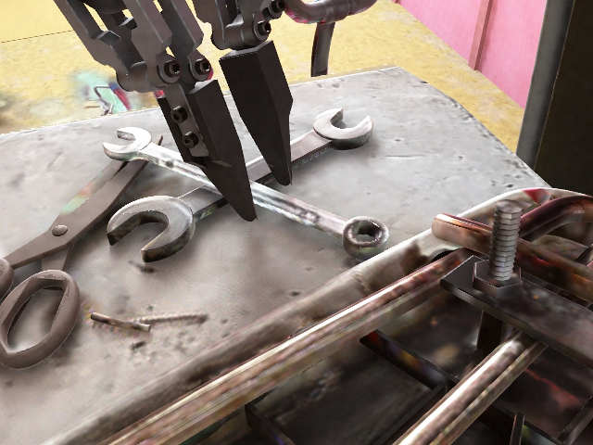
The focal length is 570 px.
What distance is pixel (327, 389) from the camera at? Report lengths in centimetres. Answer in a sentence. That's 13.7cm.
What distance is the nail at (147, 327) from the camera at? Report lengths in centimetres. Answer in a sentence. That's 19.4cm.
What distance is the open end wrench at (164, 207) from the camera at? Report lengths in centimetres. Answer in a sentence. That's 23.8cm.
